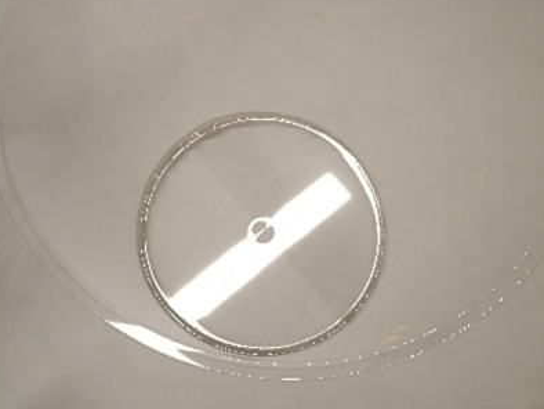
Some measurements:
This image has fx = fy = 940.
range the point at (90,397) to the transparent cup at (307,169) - 0.067 metres
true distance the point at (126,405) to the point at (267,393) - 0.029 metres
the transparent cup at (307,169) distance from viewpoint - 0.206 metres
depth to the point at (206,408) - 0.195 metres
